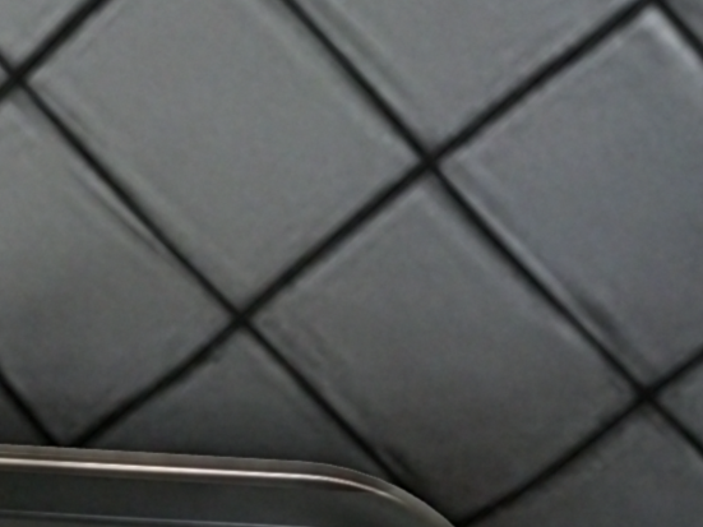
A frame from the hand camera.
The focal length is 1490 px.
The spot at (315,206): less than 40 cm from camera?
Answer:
yes
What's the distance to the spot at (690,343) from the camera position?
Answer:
21.8 cm
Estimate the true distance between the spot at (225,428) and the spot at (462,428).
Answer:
3.7 cm
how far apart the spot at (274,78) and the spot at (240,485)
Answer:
5.8 cm
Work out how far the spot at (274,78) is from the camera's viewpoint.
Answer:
21.0 cm
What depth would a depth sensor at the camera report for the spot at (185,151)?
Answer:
21.6 cm
